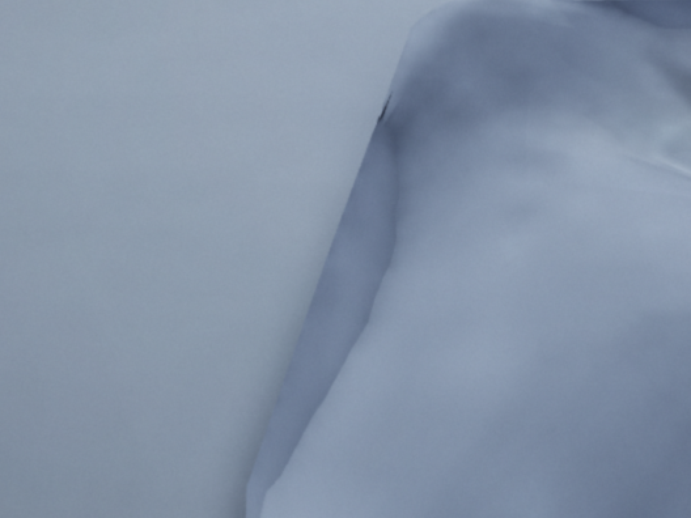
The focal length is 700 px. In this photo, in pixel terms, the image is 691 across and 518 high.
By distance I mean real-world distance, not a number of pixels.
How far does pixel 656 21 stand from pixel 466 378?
0.115 meters

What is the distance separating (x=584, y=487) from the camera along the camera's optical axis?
67 millimetres

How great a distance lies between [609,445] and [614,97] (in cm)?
8.9

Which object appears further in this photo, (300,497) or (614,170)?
(614,170)

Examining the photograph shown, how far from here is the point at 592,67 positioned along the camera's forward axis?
0.141m

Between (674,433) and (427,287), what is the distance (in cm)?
3.7

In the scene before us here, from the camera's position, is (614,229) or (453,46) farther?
(453,46)

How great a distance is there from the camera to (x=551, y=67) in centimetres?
13.7

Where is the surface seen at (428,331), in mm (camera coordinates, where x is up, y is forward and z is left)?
(-9, 88, -10)

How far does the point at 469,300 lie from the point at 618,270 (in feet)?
0.060

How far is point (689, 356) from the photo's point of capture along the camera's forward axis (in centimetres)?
7.2

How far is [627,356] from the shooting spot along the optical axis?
7.4 cm

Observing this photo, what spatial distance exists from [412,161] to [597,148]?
3.3 cm

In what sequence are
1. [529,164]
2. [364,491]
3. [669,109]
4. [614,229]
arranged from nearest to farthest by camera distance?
1. [364,491]
2. [614,229]
3. [529,164]
4. [669,109]

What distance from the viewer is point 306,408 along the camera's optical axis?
80 millimetres

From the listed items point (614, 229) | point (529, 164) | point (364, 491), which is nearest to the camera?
point (364, 491)

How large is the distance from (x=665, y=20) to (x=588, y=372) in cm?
11.3

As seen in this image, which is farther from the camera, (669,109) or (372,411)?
(669,109)

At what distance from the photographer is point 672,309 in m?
0.076

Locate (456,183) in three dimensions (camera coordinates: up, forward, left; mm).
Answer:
(12, 113, -18)

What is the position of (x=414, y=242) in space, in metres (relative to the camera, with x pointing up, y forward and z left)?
(0.003, 0.105, -0.010)

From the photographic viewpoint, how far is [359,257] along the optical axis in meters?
0.102

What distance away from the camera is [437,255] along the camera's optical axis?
10.1 centimetres
